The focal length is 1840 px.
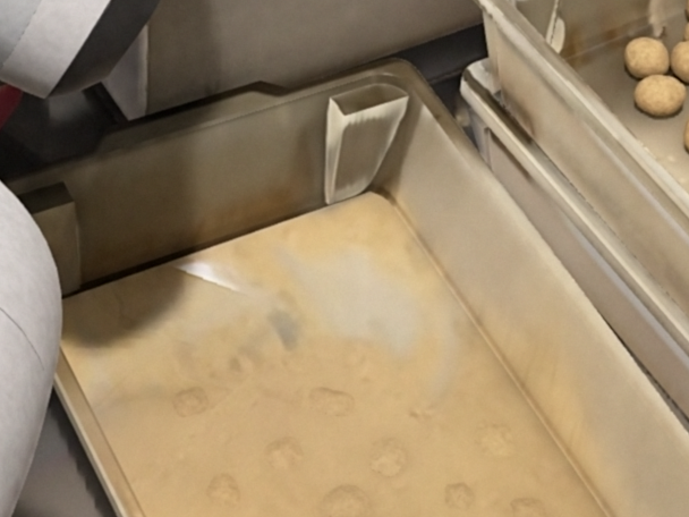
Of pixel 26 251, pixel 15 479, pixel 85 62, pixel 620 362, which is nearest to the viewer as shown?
pixel 15 479

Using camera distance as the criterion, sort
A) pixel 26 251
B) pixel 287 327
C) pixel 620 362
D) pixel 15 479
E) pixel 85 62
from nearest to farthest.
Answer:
pixel 15 479
pixel 26 251
pixel 85 62
pixel 620 362
pixel 287 327

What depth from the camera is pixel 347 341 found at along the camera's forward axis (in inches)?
45.19

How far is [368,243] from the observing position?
1.21 meters

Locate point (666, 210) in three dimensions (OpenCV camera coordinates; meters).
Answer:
(0.178, -0.027, 1.025)

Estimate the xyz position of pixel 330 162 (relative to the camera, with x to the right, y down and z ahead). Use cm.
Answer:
(-0.9, -6.3, 120.4)

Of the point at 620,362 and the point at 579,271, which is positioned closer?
the point at 620,362

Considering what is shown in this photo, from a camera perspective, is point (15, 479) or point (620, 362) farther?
point (620, 362)

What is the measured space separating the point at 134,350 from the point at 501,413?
228 millimetres

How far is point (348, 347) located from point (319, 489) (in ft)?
0.35

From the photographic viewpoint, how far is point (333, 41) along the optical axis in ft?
3.92

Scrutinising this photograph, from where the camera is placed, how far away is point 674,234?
1053mm

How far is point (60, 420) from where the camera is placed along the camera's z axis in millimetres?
1106

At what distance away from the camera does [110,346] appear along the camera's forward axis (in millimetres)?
1136

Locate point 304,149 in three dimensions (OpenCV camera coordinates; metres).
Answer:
(-0.026, -0.071, 1.190)

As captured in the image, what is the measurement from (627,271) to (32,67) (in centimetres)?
42.4

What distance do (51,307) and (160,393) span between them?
471 mm

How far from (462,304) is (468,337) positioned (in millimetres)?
25

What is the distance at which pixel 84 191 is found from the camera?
1.12m

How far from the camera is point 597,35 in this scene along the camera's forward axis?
1.22 m

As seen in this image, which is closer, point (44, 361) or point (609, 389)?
point (44, 361)

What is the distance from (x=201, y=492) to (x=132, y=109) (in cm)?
25.2

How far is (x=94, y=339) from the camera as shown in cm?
113.9
